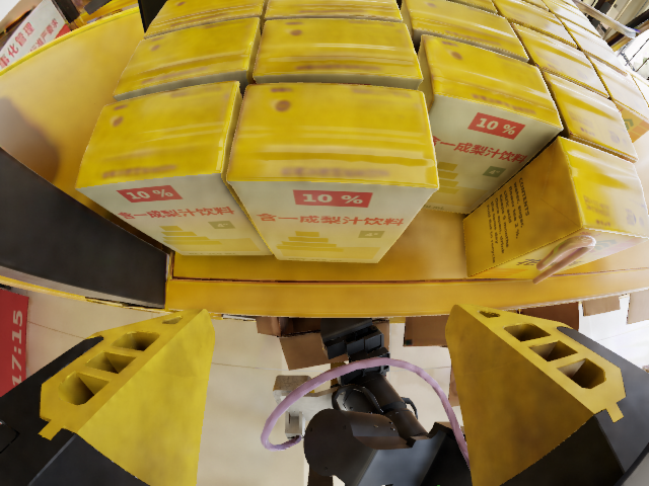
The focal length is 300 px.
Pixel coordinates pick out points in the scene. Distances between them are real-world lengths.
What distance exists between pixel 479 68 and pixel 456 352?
0.367ft

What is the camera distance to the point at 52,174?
204 mm

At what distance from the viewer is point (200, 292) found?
179 millimetres

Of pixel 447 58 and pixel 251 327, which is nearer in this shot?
pixel 447 58

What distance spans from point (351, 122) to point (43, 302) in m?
1.499

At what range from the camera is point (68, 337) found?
0.849 m

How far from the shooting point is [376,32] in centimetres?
10.3

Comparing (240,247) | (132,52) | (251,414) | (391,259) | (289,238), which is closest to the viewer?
(289,238)

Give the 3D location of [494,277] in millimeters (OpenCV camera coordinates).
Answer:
(114, 23, 178)

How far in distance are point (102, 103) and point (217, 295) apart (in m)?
0.242

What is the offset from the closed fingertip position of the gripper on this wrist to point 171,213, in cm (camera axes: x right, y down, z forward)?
(-6.4, -3.8, 1.7)

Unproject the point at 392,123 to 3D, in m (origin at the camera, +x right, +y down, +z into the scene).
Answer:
(0.022, -0.038, 0.089)

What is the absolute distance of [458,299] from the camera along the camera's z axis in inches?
7.05

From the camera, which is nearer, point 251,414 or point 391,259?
point 391,259

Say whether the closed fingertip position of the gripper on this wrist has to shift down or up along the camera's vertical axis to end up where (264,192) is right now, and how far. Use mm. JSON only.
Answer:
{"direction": "up", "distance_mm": 41}

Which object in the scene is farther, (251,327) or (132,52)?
(251,327)

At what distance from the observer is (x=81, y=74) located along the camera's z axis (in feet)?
0.799

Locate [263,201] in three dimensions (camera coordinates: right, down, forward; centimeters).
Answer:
(-2.0, -1.3, 9.6)

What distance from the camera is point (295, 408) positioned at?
294 millimetres

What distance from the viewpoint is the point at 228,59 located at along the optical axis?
0.098 m

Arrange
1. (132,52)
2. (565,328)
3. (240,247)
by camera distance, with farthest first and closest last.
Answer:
(132,52) > (240,247) > (565,328)

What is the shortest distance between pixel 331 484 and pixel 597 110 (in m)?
0.552

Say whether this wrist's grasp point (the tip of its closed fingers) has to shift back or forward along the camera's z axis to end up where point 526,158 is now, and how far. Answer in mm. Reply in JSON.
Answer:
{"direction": "forward", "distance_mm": 25}

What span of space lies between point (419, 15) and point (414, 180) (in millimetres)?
94

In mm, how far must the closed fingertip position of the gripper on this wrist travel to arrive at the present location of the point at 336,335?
231

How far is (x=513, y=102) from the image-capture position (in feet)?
0.309

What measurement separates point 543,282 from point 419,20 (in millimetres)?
193
